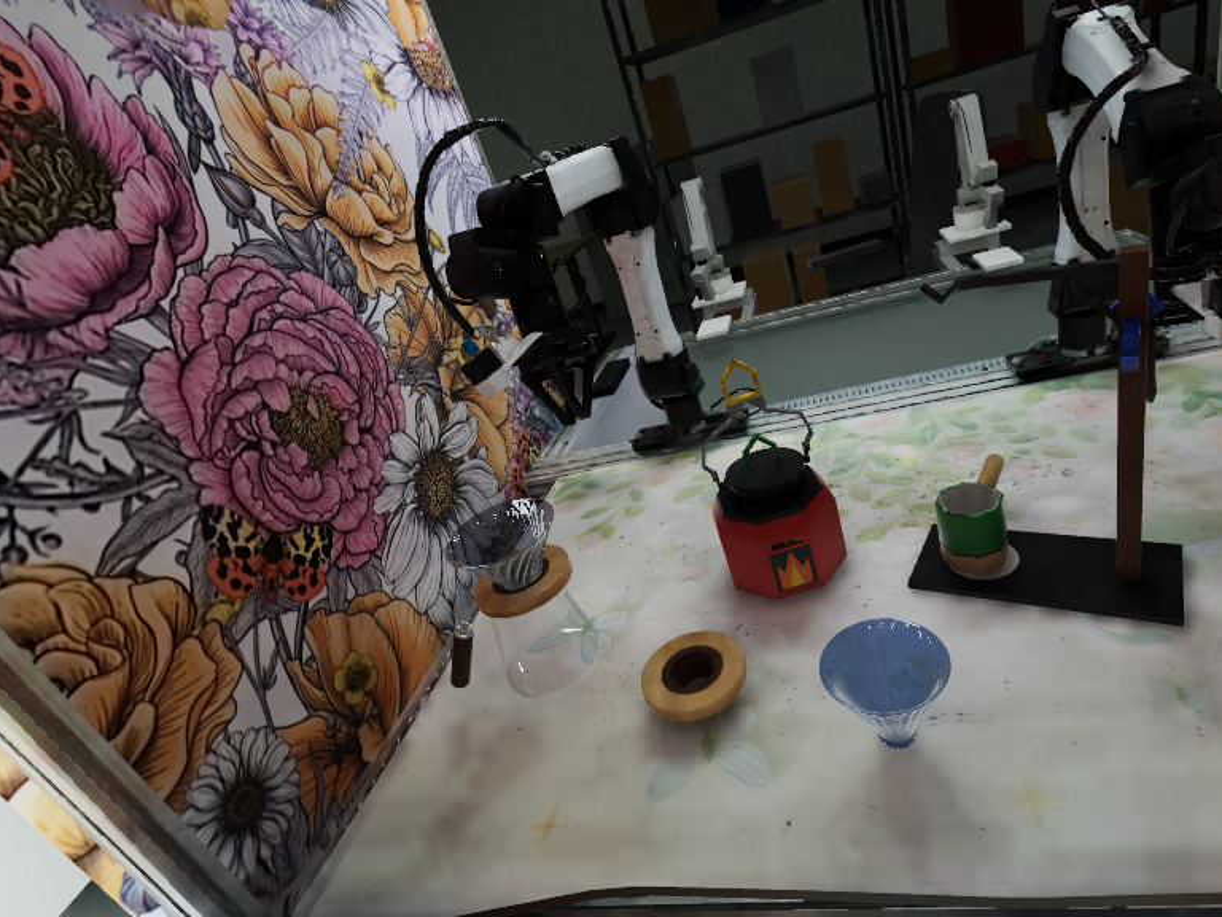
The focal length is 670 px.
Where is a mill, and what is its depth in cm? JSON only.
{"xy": [979, 550], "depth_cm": 64.4}
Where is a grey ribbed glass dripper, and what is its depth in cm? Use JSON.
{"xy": [508, 561], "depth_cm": 60.9}
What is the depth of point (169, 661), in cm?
55.9
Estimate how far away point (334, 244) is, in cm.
84.5
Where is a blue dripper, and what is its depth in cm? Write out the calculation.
Location: (890, 685)
Edge pixels: (844, 628), (928, 707)
Span in pixels = sqrt((928 - 844)**2 + (707 - 628)**2) = 115 px
Real span ~ 9.1 cm
Depth = focal length * real span / span in pixels = 670 * 9.1 / 115 = 53.0 cm
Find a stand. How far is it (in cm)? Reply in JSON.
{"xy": [1124, 569], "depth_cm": 59.7}
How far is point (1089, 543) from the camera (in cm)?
65.4
